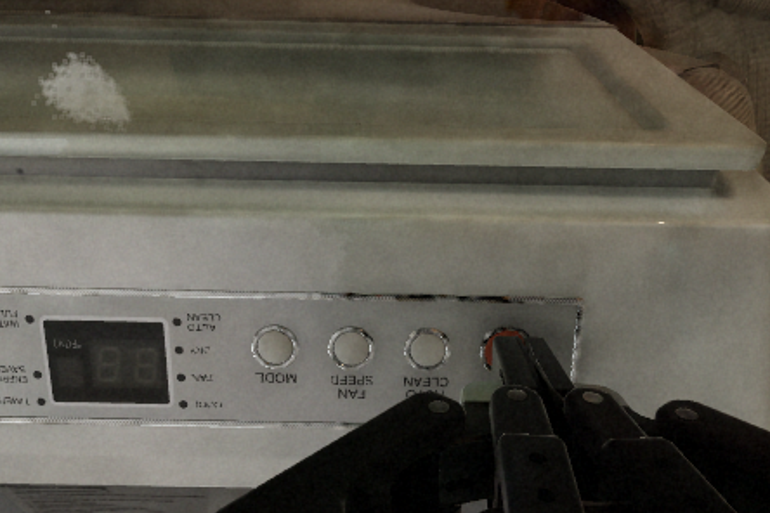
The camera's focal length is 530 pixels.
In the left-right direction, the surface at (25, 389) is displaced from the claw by 17 cm left.
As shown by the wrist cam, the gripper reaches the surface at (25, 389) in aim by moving down.
